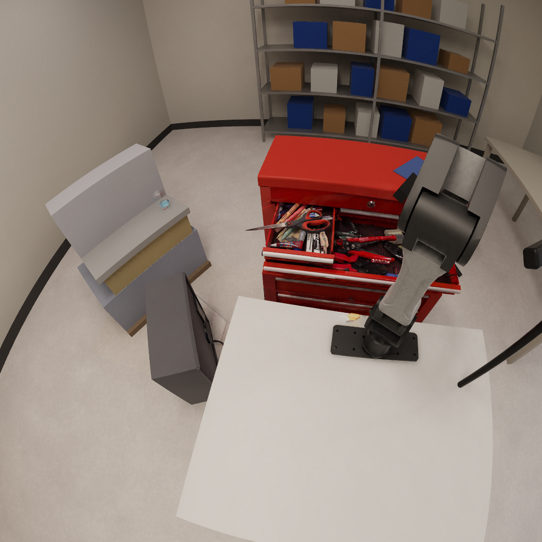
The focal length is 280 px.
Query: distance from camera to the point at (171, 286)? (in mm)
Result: 1210 mm
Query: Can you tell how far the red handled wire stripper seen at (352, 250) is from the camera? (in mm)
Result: 719 mm
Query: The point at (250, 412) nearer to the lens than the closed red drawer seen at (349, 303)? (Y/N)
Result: Y
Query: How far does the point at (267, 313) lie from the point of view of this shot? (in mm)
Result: 642 mm
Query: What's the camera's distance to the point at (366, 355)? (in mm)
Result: 554 mm
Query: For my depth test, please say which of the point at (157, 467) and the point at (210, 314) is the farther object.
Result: the point at (210, 314)
